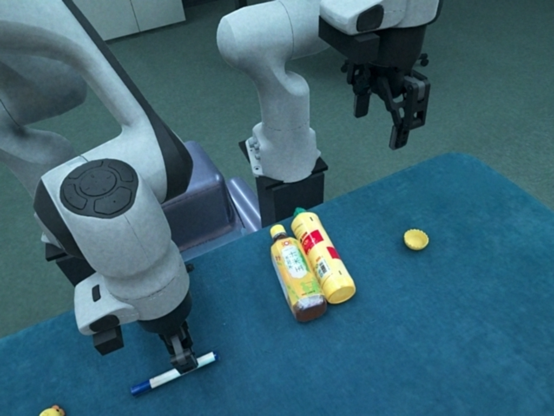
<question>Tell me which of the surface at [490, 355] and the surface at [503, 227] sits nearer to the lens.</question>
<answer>the surface at [490, 355]</answer>
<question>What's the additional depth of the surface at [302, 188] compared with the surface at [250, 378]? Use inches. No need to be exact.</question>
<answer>14 inches</answer>
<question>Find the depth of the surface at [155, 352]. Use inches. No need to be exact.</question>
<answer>26 inches</answer>
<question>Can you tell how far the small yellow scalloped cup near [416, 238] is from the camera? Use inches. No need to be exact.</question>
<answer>32 inches</answer>
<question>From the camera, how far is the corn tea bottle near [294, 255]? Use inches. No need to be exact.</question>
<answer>28 inches</answer>
